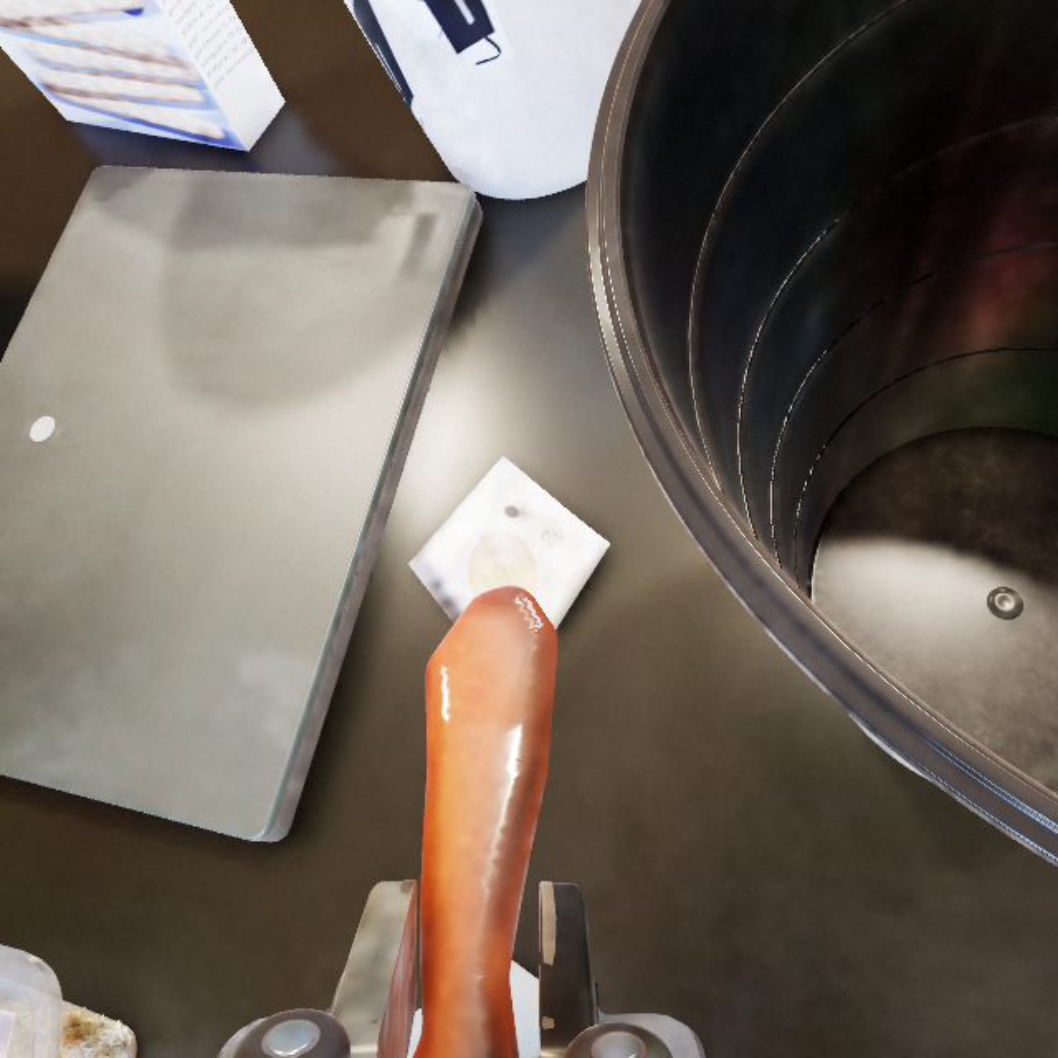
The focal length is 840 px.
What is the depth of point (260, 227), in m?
0.53
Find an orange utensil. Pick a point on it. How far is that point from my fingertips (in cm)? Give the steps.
Where the fingertips would meet: pixel (478, 944), depth ≈ 13.1 cm
Orange utensil: pixel (480, 870), depth ≈ 13.4 cm
Ahead = object depth - fingertip depth = 13.4 - 13.1 = 0.3 cm
Right of the fingertips ≈ 0.0 cm
Down from the fingertips ≈ -1.0 cm
Total distance = √(ahead² + right² + down²) = √(0.3² + 0.0² + (-1.0)²) = 1.0 cm
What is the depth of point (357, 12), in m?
0.42
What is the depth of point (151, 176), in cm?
57.1
